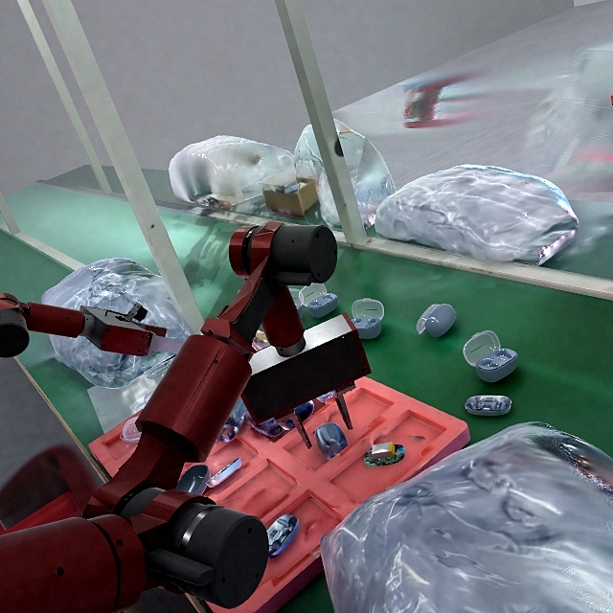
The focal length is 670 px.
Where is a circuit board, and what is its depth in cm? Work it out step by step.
Pixel: (381, 455)
Edges: (364, 457), (405, 450)
Size in the image = sqrt((405 - 364)^2 + (457 - 450)^2) = 42 px
Actual size ≈ 5.4 cm
Depth = focal length * actual size / size in the image = 670 * 5.4 / 42 = 86.1 cm
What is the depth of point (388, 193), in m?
1.766
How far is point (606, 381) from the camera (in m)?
0.874
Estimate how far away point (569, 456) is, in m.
0.563
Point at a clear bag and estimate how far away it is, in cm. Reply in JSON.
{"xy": [224, 183], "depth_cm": 232.0}
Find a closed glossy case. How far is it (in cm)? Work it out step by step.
Pixel: (327, 440)
Edges: (317, 446), (343, 433)
Size in the image = sqrt((343 - 317)^2 + (446 - 433)^2) = 29 px
Actual size ≈ 4.0 cm
Depth = focal length * actual size / size in the image = 670 * 4.0 / 29 = 92.4 cm
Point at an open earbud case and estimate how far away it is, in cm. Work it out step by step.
Pixel: (491, 361)
Edges: (469, 339), (508, 374)
Size in the image = sqrt((508 - 469)^2 + (374 - 339)^2) = 52 px
Actual size ≈ 7.4 cm
Depth = focal length * actual size / size in the image = 670 * 7.4 / 52 = 95.3 cm
